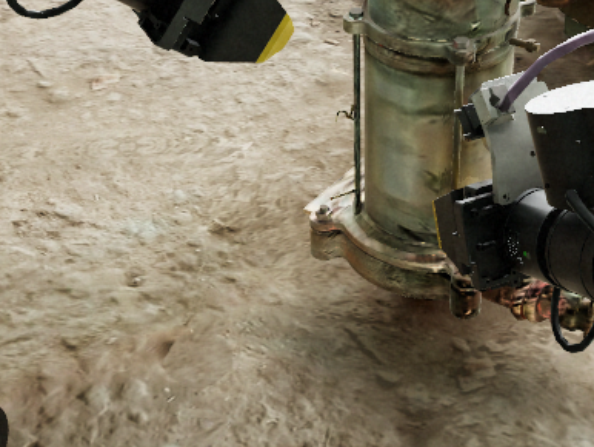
Tell me if the surface at (473, 315) is nearer to the camera than 70 inches. Answer: Yes.
depth of the surface at (485, 202)
(Unit: inches) Leave out the unit. Answer: 30.3
I want to know how far the surface at (313, 248) is from the camera. (Unit: inches) Leave out the unit. Answer: 38.0
What's the distance from my viewpoint to the surface at (397, 25)? (Unit: inches) Leave out the unit. Answer: 32.4
how far between the surface at (313, 248) and the surface at (205, 25)
(Unit: inches) Leave out the unit. Answer: 11.5
What's the z-distance of the surface at (205, 25) from the camera? (Unit: inches) Leave out the unit. Answer: 28.2
